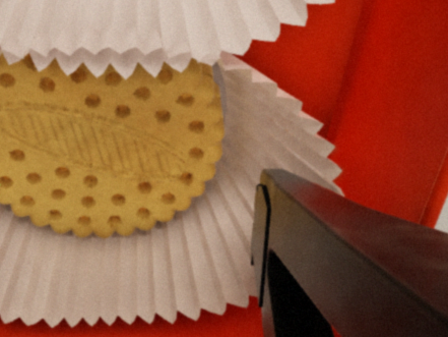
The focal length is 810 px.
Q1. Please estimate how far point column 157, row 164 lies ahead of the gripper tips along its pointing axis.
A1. about 2.4 cm

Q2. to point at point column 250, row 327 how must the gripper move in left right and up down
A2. right 3.2 cm and down 3.6 cm

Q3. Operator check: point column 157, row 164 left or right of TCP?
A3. right

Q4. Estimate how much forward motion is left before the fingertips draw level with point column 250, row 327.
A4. about 1.6 cm

